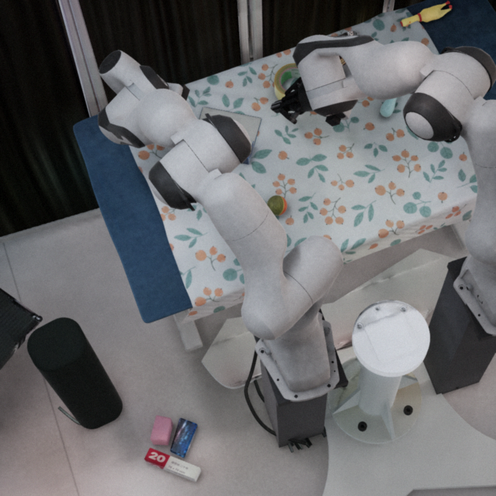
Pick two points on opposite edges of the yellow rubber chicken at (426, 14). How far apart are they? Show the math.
Actual size: about 14.7 cm
Opposite edges: (401, 24), (451, 6)
Size in pixels = sqrt((451 - 401)^2 + (24 - 6)^2) = 53 px
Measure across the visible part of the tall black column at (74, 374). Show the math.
Actual size: about 14.4 cm
Opposite edges: (52, 387), (99, 360)
Size in pixels = sqrt((99 - 52)^2 + (387 - 360)^2) = 54 px
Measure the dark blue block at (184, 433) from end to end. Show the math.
Actual size: about 10.9 cm
Opposite edges: (176, 455), (189, 420)
Size in pixels = sqrt((189 - 176)^2 + (455 - 420)^2) = 37 px
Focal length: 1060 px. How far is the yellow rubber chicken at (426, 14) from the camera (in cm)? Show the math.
Depth = focal length * actual size / size in pixels = 1060 * 14.7 / 53 = 294.0 cm
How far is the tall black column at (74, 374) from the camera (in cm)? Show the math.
Depth = focal length * actual size / size in pixels = 1060 * 14.4 / 54 = 282.7 cm
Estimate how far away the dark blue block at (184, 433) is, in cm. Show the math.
Depth = focal length * actual size / size in pixels = 1060 * 10.9 / 37 = 312.3 cm
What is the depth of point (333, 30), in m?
3.325
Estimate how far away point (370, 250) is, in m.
2.667
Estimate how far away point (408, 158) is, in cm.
269.5
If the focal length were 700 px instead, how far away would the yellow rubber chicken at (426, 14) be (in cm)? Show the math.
Depth = focal length * actual size / size in pixels = 700 * 14.7 / 53 = 194.2 cm
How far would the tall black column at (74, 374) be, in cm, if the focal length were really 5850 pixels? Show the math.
Depth = focal length * actual size / size in pixels = 5850 * 14.4 / 54 = 1560.0 cm
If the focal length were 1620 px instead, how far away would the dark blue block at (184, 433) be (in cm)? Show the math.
Depth = focal length * actual size / size in pixels = 1620 * 10.9 / 37 = 477.2 cm
